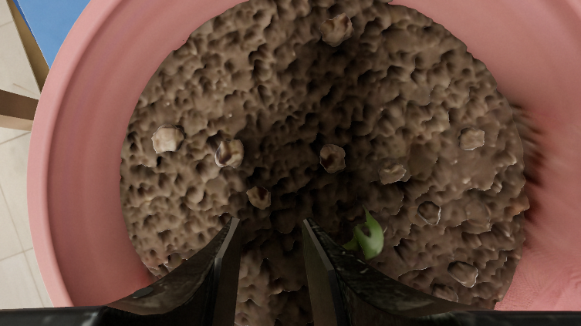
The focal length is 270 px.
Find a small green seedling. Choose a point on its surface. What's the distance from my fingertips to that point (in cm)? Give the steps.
Where the fingertips would meet: pixel (270, 217), depth ~ 13.9 cm
Small green seedling: pixel (377, 241), depth ~ 18.1 cm
Ahead = object depth - fingertip depth = 18.1 - 13.9 = 4.2 cm
Right of the fingertips ~ 7.3 cm
Down from the fingertips ~ 2.5 cm
Distance = sqrt(ahead**2 + right**2 + down**2) = sqrt(4.2**2 + 7.3**2 + 2.5**2) = 8.8 cm
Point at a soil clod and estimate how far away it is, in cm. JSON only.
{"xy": [234, 149], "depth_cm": 16.8}
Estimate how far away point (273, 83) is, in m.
0.177
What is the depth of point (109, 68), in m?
0.151
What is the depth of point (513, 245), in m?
0.180
